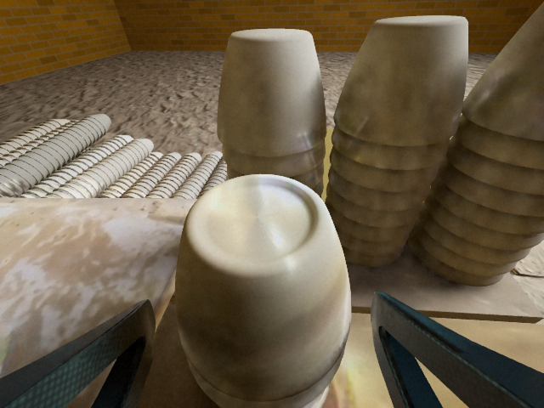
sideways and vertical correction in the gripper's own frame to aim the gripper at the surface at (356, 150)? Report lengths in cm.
The sideways and vertical offset from the gripper's axis to the surface at (356, 150) is 5.5 cm to the right and 5.2 cm up.

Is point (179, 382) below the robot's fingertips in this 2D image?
Yes.

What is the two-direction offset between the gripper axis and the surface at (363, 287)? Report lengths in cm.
Aligning the claw with the surface at (363, 287) in gripper coordinates takes 7.4 cm to the right and 4.8 cm down.

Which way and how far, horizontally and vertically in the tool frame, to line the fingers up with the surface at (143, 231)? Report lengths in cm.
The in-plane displacement from the gripper axis to the surface at (143, 231) amounts to 10.4 cm to the left and 2.4 cm down.

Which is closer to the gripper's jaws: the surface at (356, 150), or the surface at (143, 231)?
Measured against the surface at (356, 150) and the surface at (143, 231), the gripper tips sit closer to the surface at (356, 150).

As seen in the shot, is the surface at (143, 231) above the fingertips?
Yes.

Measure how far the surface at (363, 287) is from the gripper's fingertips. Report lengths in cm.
The surface at (363, 287) is located 11.1 cm from the end effector's fingertips.

